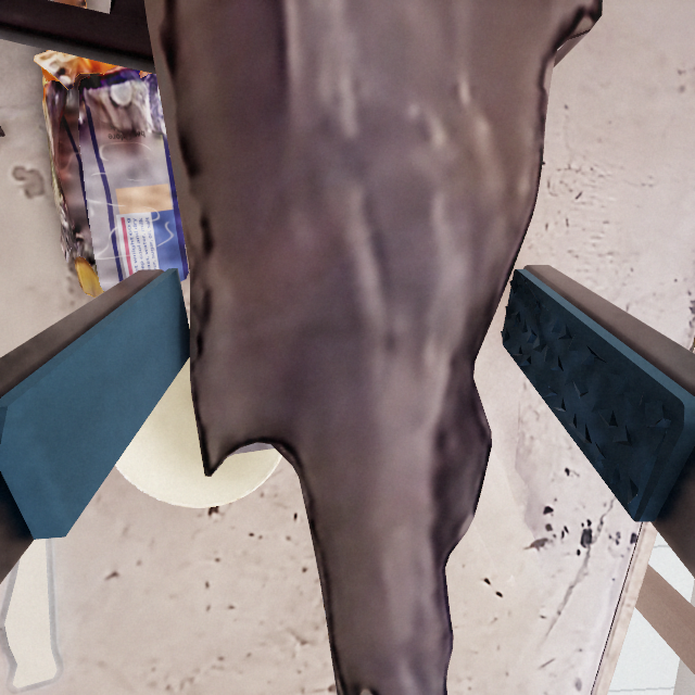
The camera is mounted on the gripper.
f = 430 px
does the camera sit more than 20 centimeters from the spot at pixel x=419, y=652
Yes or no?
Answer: no
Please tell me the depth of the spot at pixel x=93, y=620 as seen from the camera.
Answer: approximately 32.4 centimeters
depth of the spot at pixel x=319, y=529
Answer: approximately 9.2 centimeters
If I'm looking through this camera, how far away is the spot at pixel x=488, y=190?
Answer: approximately 7.4 centimeters
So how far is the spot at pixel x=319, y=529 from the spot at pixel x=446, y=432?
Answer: approximately 3.5 centimeters
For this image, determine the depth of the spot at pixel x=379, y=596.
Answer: approximately 9.2 centimeters
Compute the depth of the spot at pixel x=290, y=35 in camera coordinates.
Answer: approximately 7.5 centimeters
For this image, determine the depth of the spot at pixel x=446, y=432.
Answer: approximately 8.2 centimeters
